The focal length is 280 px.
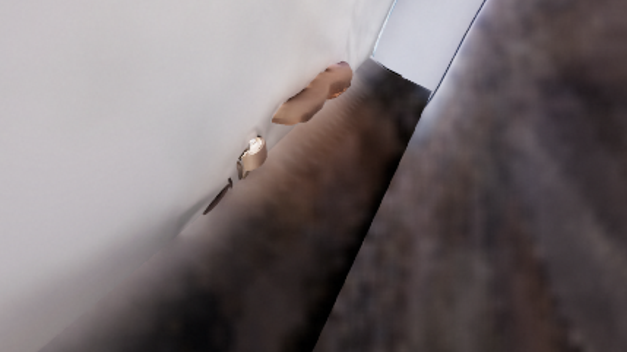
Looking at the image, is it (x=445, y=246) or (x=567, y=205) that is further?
(x=445, y=246)

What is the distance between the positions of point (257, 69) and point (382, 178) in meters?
0.226

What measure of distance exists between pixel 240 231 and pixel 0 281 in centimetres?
14.8

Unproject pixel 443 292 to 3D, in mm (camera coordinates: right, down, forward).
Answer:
(98, 88, 211)

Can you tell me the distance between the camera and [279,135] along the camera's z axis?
1.198ft

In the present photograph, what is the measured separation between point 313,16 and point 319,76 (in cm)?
9.5

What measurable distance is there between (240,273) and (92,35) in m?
0.178

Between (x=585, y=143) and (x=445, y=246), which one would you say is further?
(x=445, y=246)

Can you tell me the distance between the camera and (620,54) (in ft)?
0.422

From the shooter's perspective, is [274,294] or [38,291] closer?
[38,291]

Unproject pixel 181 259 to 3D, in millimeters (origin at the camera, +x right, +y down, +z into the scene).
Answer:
(-102, 64, 221)

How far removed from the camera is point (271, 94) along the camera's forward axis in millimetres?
308

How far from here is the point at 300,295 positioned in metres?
0.230

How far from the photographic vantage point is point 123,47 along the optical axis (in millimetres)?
140

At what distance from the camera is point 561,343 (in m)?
0.095

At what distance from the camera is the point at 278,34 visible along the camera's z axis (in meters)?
0.273

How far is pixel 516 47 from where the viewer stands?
265mm
